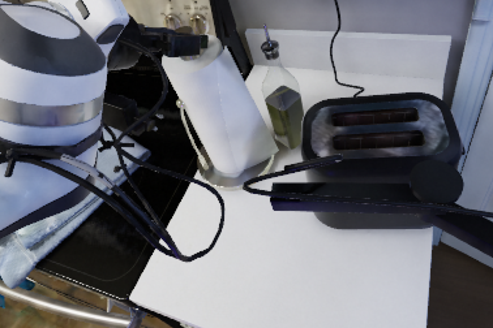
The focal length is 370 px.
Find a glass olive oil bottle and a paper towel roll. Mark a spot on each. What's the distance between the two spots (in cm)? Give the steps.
Glass olive oil bottle: at (282, 104), depth ≈ 69.7 cm
Paper towel roll: at (210, 172), depth ≈ 78.5 cm
Difference across the image ≈ 20.7 cm
Depth difference = 78.5 - 69.7 = 8.8 cm
Straight-line distance = √(difference across the image² + depth difference²) = √(20.7² + 8.8²) = 22.5 cm
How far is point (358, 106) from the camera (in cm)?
59.9
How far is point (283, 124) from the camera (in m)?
0.742
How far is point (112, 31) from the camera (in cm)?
38.8
